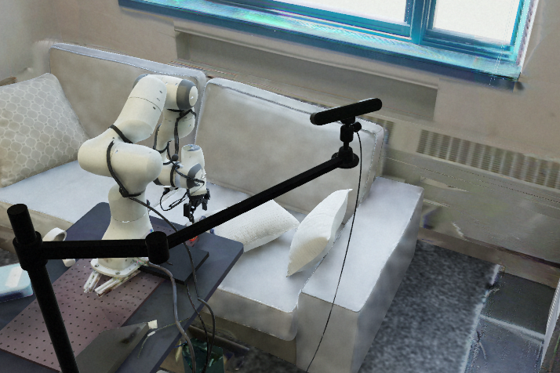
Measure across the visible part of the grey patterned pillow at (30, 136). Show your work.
Physical size ≈ 46.2 cm
Edge pixels: (11, 83), (44, 171)
Apparent size = √((44 - 11)² + (171 - 83)²) = 94 px
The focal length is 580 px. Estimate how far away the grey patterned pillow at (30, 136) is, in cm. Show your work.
Distance = focal length · physical size / apparent size = 580 · 46.2 / 94 = 285.1 cm
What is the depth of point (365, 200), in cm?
267.1
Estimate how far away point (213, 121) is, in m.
2.821
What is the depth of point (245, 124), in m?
2.771
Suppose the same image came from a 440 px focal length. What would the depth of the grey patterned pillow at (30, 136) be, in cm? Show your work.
Distance = focal length · physical size / apparent size = 440 · 46.2 / 94 = 216.3 cm
